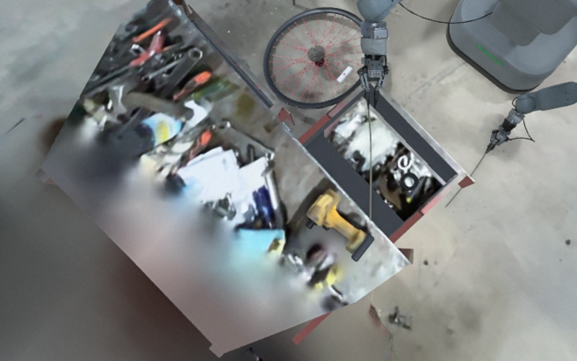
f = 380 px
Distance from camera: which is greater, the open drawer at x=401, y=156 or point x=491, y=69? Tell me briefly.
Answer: Probably point x=491, y=69.
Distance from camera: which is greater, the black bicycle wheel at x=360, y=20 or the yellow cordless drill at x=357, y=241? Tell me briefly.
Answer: Probably the black bicycle wheel.
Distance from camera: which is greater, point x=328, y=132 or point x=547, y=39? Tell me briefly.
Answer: Probably point x=547, y=39.
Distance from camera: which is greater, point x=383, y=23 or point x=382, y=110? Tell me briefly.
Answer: Probably point x=382, y=110.
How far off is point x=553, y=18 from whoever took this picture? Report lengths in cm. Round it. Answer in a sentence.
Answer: I'd estimate 129 cm.
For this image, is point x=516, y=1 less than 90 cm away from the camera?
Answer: No.
